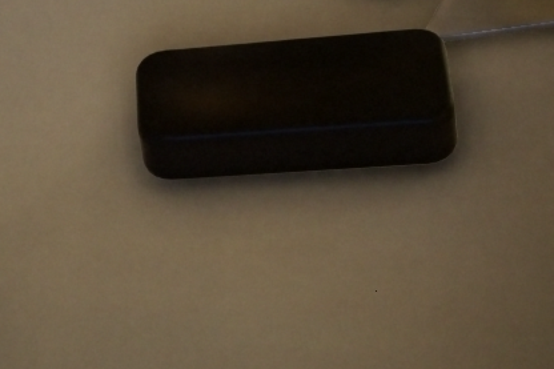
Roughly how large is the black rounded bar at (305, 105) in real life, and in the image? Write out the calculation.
Real size: about 8.1 cm
Opposite edges: (137, 120), (452, 93)
Size in the image = sqrt((452 - 137)^2 + (120 - 93)^2) = 316 px
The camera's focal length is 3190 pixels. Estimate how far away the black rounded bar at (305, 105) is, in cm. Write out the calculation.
Distance = focal length * real size / size in the image = 3190 * 8.1 / 316 = 81.8 cm
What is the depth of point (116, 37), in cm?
87.4
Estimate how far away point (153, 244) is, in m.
0.806
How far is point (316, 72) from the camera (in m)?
0.824
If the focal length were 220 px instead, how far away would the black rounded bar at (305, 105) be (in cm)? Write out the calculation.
Distance = focal length * real size / size in the image = 220 * 8.1 / 316 = 5.6 cm
